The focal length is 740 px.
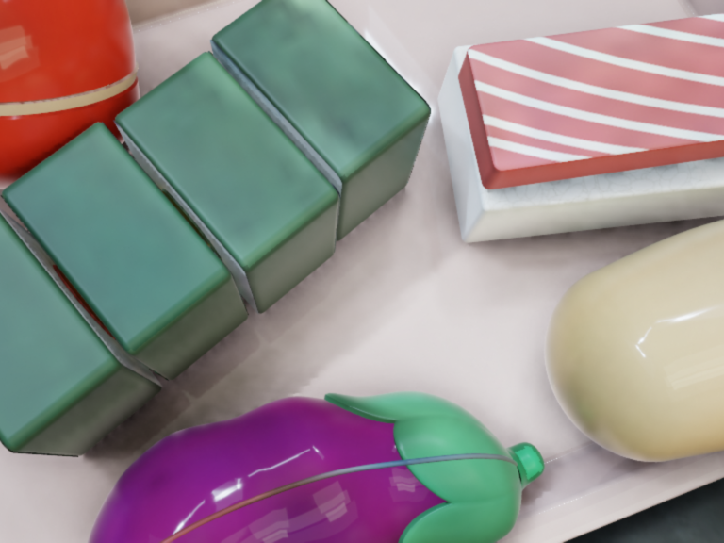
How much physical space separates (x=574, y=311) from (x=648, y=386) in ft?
0.060

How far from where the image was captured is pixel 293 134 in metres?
0.131

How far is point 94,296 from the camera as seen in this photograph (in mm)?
118

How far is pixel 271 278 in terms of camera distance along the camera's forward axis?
0.136 metres

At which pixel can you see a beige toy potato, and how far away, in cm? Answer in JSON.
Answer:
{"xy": [649, 353], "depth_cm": 12.1}

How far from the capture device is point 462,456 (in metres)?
0.122

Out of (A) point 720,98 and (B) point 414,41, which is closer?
(A) point 720,98

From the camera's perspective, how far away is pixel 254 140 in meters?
0.127

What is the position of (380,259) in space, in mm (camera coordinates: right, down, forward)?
(4, -3, 162)

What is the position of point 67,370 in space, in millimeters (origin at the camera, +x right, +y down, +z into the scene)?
(-46, 16, 114)

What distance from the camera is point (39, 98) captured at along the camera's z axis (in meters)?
0.121

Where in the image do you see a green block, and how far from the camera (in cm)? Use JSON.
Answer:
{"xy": [74, 214], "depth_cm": 12.1}

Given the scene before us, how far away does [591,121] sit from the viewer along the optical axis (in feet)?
0.446

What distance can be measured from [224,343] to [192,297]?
37 millimetres

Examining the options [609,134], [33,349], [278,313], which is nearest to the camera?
[33,349]

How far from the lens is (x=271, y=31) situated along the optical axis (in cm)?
13.2

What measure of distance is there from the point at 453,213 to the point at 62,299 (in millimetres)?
86

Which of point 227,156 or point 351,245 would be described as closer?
point 227,156
